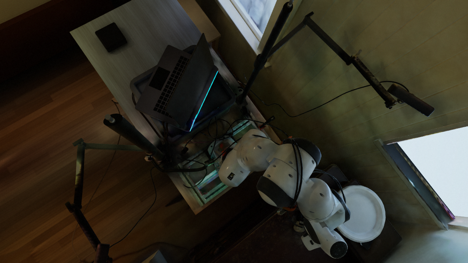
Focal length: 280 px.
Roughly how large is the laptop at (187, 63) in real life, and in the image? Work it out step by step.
Real span ≈ 42.6 cm
Opposite edges: (161, 120), (202, 32)
Span in the image = √((202 − 161)² + (120 − 32)²) = 97 px
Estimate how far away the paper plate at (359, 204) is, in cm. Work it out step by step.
Real span ≈ 26.0 cm
Opposite edges: (358, 242), (366, 187)
Span in the image = √((366 − 358)² + (242 − 187)²) = 56 px
Depth = focal length × real span / span in the image = 280 × 26.0 / 56 = 130.0 cm
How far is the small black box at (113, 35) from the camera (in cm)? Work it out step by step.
Real span ≈ 11.9 cm
Opposite edges: (102, 43), (120, 31)
Span in the image = √((120 − 102)² + (43 − 31)²) = 22 px
Depth = focal length × real span / span in the image = 280 × 11.9 / 22 = 151.5 cm
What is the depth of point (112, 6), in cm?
202.6
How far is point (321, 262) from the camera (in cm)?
141.0
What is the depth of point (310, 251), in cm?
141.5
